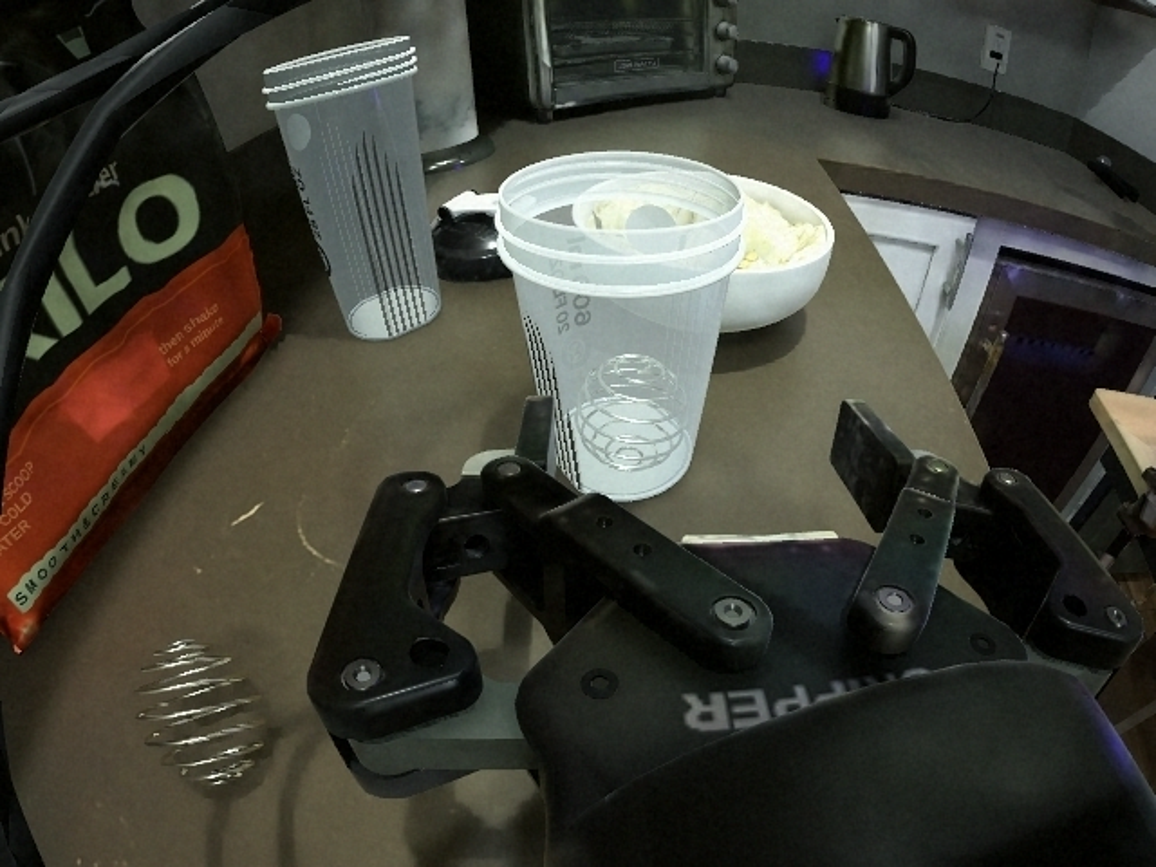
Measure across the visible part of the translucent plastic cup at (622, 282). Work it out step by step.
Actual size ≈ 15.2 cm
Edge pixels: (622, 151), (622, 500)
Size in pixels = 500 − 151 = 349 px
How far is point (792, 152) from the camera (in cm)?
66.0
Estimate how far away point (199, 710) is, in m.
0.139
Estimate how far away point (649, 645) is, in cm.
7.6
